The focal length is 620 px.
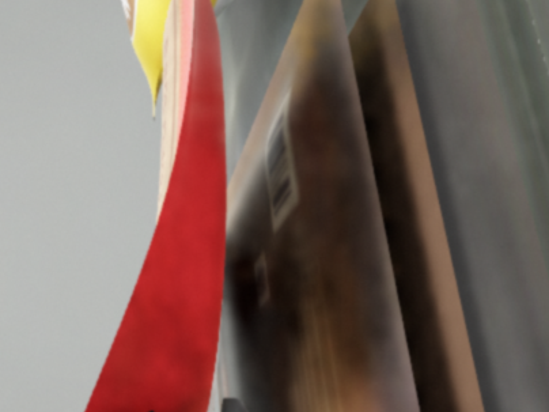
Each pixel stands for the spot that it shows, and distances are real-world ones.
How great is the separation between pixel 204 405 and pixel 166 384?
19 millimetres

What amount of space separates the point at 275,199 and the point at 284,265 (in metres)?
0.023

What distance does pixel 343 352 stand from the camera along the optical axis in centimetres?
15.5

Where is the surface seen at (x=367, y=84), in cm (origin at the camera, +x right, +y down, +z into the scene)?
(2.6, -3.4, 18.2)

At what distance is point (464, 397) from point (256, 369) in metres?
0.109

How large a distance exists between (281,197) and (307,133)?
0.024 metres

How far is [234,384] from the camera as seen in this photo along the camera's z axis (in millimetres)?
283

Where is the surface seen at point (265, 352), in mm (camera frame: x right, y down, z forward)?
(-3, 52, 218)

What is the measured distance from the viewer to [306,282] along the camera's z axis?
0.173 m

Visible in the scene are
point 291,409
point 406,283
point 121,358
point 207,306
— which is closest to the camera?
point 121,358

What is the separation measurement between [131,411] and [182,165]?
1.59 inches

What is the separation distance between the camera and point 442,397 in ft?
0.477

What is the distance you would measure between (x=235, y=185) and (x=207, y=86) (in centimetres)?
16.1

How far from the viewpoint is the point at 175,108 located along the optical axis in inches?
5.25

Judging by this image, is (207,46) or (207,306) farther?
(207,46)

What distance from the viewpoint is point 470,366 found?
0.135 m

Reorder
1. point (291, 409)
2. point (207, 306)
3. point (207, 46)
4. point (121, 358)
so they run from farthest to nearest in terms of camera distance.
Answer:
point (291, 409)
point (207, 46)
point (207, 306)
point (121, 358)

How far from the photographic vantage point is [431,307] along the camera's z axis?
150mm

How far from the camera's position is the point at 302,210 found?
6.96 inches

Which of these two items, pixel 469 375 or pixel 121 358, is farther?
pixel 469 375

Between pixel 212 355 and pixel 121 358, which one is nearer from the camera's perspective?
pixel 121 358

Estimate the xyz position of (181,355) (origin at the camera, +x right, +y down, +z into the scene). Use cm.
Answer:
(-1.6, 2.6, 10.5)

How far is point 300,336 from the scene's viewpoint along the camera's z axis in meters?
0.177
